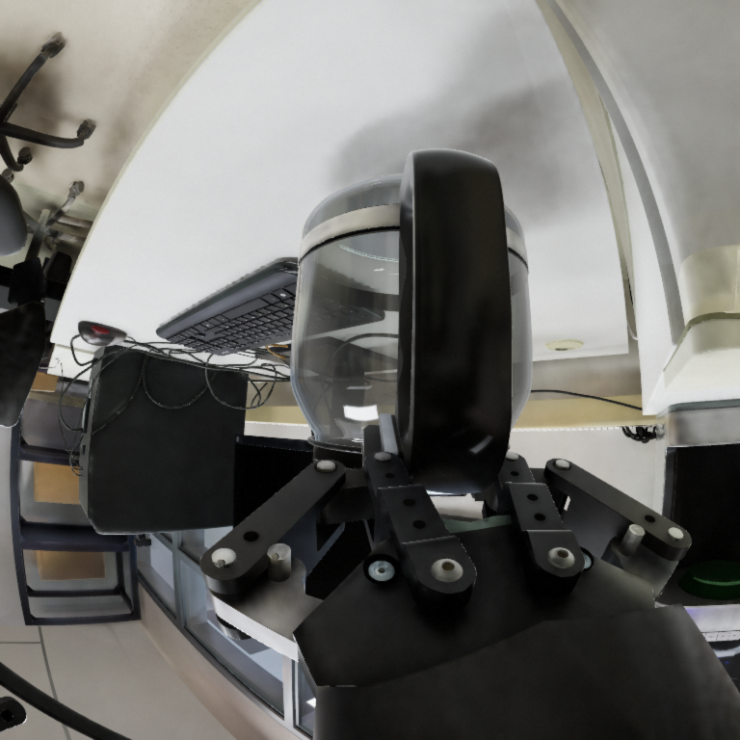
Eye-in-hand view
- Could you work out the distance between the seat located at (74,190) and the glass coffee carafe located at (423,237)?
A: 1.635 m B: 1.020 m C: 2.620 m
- A: 1.635 m
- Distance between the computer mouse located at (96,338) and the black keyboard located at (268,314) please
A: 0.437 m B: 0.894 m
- A: 0.437 m
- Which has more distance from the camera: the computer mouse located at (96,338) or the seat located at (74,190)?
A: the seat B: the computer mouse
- A: the seat
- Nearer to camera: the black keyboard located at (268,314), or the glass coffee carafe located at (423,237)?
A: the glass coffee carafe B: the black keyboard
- A: the glass coffee carafe
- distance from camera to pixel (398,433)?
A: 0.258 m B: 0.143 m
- B: 0.143 m
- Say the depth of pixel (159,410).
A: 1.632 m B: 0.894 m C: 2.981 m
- B: 0.894 m
